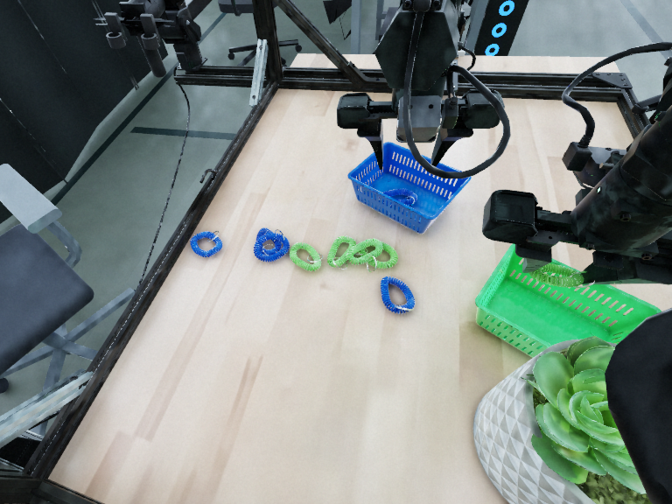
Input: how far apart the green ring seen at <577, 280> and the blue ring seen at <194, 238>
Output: About 50.9 centimetres.
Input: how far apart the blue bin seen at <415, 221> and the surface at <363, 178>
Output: About 12.2 centimetres.
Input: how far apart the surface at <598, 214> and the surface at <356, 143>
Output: About 46.9 centimetres.
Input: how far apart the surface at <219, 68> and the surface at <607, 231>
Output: About 92.4 centimetres.
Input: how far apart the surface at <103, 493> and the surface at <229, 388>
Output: About 16.4 centimetres.
